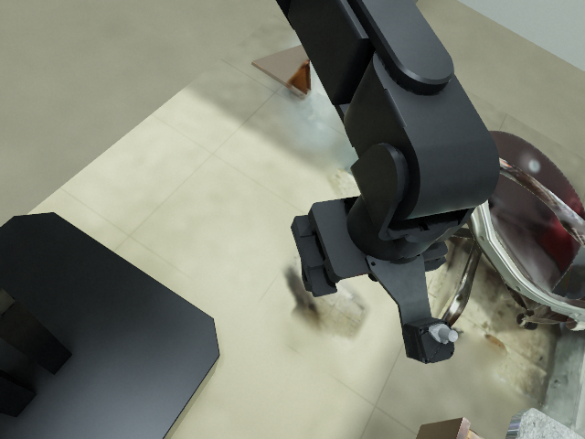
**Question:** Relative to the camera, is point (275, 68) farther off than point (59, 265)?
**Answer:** yes

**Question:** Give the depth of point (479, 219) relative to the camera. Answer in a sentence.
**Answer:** From the lens, point (479, 219) is about 1045mm away.

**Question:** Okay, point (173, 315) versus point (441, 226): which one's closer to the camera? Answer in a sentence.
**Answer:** When point (173, 315) and point (441, 226) are compared by distance to the camera, the closer is point (441, 226).

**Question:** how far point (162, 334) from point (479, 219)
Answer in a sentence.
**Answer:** The estimated distance from point (479, 219) to point (162, 334) is 805mm.

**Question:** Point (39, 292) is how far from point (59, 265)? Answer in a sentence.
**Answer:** Point (59, 265) and point (39, 292) sit about 72mm from each other.

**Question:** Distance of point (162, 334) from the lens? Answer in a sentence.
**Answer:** Looking through the camera, point (162, 334) is about 970mm away.

